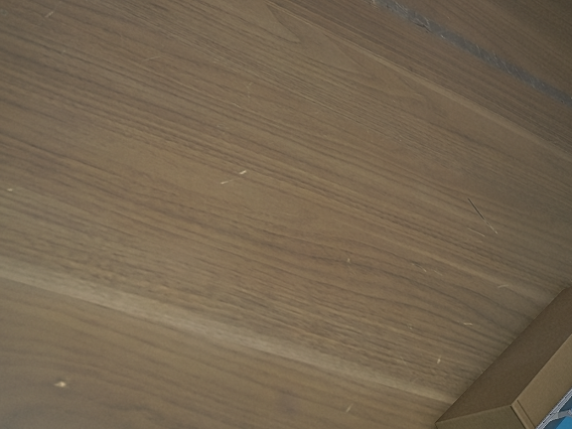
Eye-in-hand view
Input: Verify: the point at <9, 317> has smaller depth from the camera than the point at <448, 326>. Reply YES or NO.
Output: YES
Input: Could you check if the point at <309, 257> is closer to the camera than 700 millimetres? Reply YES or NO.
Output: YES
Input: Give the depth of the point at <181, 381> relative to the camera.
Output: 335 millimetres
